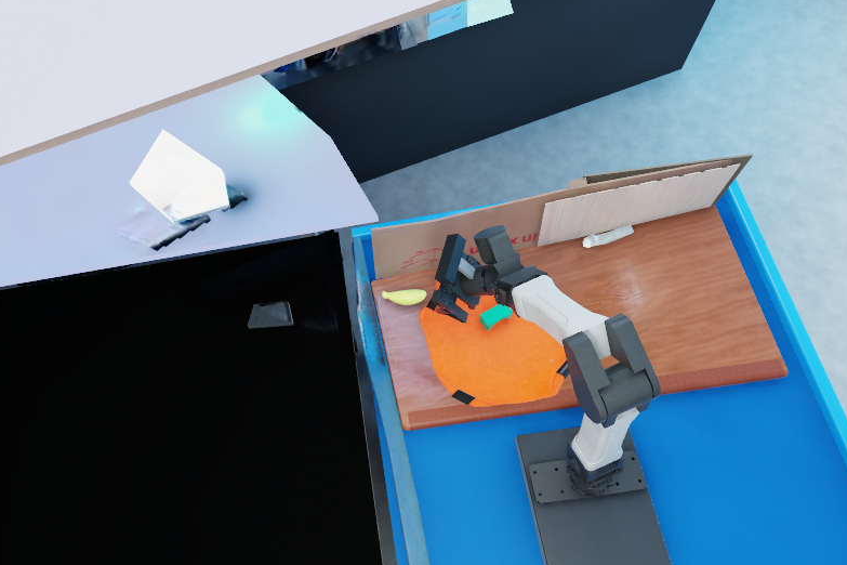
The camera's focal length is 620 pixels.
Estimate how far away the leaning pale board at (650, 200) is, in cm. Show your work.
Actual size ~ 38.0 cm
Edges: (541, 224), (724, 185)
Apparent size = sqrt((724 - 541)**2 + (224 - 185)**2) = 187 px
Distance from the camera = focal length * actual size / apparent size = 620 * 38.0 / 187 = 126.0 cm
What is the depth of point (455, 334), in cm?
130.4
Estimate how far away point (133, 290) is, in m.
1.498
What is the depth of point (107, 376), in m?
1.415
